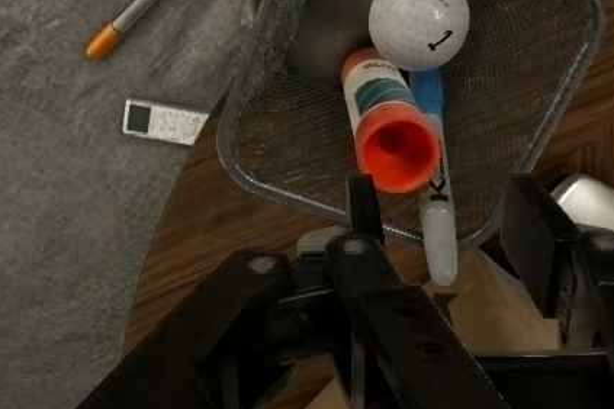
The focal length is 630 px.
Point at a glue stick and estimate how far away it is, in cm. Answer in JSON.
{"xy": [381, 112], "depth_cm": 20.7}
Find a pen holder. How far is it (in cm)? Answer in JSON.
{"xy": [343, 32], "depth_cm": 29.2}
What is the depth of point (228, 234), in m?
0.336
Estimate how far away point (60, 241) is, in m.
0.872
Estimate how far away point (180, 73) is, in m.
0.788
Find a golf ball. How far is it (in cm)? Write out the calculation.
Location: (405, 12)
Edges: (368, 19), (468, 19)
Span in the image = 468 − 368 = 100 px
True span ≈ 4.1 cm
Distance = focal length × true span / span in the image = 630 × 4.1 / 100 = 25.8 cm
